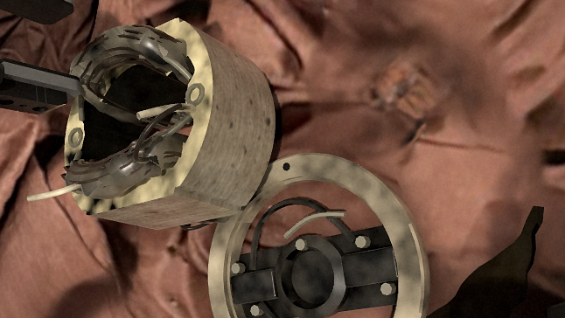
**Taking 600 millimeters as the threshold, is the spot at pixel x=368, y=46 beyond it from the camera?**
No.

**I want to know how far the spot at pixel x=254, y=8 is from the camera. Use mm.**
315 millimeters.

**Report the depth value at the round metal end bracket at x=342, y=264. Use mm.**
272 millimeters.

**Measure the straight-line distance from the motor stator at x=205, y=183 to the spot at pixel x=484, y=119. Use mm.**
114 millimeters.

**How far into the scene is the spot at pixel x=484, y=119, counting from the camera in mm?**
253 millimeters.

